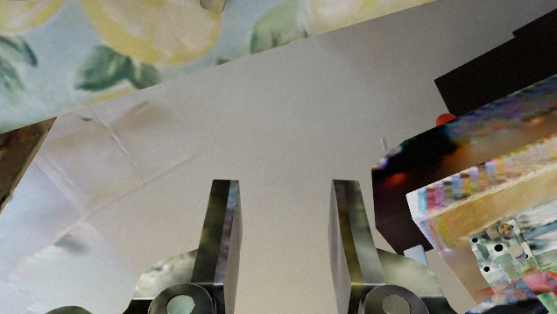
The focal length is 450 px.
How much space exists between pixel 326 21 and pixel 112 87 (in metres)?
0.141

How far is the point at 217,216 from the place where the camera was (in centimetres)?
10.6

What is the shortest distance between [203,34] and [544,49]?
82.0 cm

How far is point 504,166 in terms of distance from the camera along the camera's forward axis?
13.39 inches

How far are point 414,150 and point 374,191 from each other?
57 millimetres

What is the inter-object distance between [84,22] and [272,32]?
0.109 meters

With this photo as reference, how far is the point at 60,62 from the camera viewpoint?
277 millimetres

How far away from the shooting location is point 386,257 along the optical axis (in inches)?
3.95

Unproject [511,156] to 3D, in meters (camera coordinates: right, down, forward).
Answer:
(0.178, 0.000, 0.343)

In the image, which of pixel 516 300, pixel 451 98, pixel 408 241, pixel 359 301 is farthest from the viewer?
pixel 451 98

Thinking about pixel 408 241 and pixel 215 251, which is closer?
pixel 215 251

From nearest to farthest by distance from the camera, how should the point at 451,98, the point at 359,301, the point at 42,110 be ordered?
1. the point at 359,301
2. the point at 42,110
3. the point at 451,98

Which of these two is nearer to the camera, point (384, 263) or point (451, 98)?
point (384, 263)

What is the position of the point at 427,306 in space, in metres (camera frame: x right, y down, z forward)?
(0.030, 0.030, 0.089)

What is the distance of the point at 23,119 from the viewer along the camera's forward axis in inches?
12.03

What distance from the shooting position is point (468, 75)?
3.068 ft

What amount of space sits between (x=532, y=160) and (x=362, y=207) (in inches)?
10.85

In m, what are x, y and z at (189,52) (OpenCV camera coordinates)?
(-0.054, -0.063, 0.271)

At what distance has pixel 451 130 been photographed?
16.75 inches

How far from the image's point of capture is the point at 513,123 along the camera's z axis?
0.387 metres

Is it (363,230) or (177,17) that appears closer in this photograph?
(363,230)

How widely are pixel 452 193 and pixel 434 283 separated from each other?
0.277m

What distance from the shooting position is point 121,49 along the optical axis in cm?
27.1
